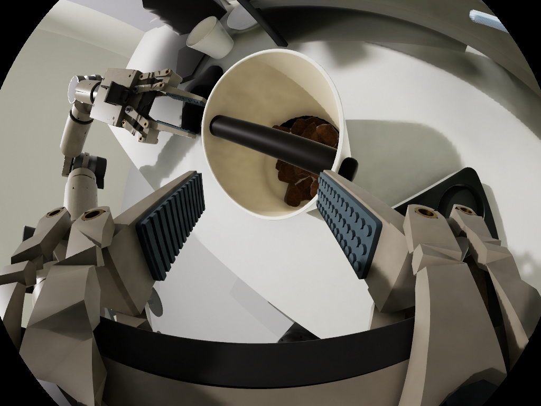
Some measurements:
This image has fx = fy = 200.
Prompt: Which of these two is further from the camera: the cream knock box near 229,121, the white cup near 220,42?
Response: The white cup is the more distant one.

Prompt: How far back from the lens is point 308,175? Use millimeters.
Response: The camera is 259 mm from point 308,175.

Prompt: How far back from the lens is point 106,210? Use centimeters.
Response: It's roughly 3.5 cm from the lens.

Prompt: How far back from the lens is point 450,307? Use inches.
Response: Estimated at 0.5 in.

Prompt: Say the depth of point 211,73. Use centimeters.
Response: Approximately 37.2 cm.

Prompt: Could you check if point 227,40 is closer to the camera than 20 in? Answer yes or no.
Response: Yes

